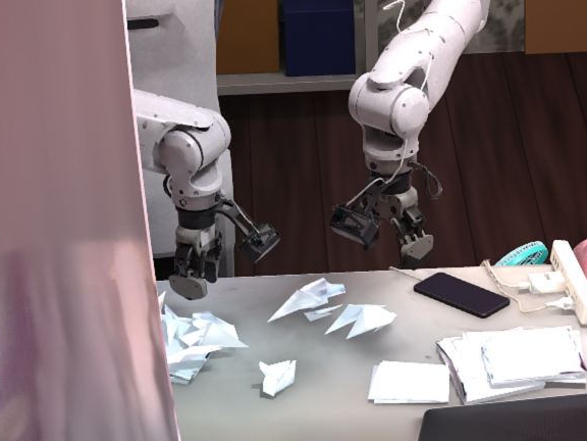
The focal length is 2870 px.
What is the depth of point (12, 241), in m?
3.846
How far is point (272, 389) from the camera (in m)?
4.290
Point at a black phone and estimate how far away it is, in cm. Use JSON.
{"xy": [482, 302], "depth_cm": 451.3}
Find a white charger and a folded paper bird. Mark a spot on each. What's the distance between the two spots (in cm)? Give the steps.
White charger: pixel (540, 282), depth ≈ 453.8 cm
Folded paper bird: pixel (302, 296), depth ≈ 448.9 cm
Difference in the image plane ≈ 37.8 cm
Depth difference = 453.8 - 448.9 = 4.9 cm
Distance = √(difference in the image plane² + depth difference²) = √(37.8² + 4.9²) = 38.1 cm
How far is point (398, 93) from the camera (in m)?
4.145
